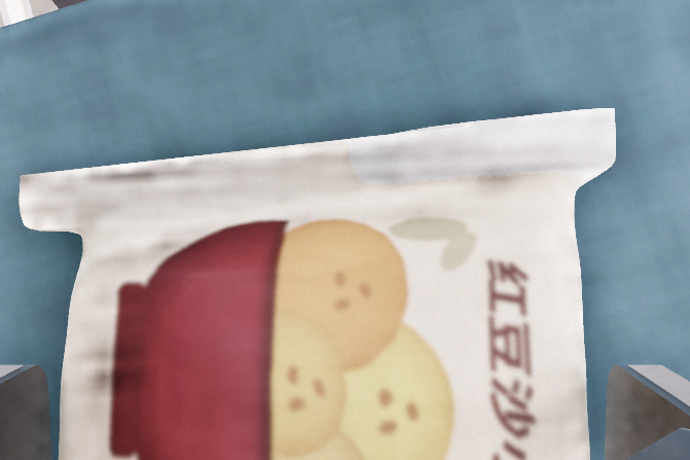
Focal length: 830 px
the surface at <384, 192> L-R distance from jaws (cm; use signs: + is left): -0.9
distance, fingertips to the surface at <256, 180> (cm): 4.0
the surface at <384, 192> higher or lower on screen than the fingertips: higher
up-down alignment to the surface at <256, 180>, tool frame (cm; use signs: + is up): 3.8
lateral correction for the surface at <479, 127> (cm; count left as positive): -2.5
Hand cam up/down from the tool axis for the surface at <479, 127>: up
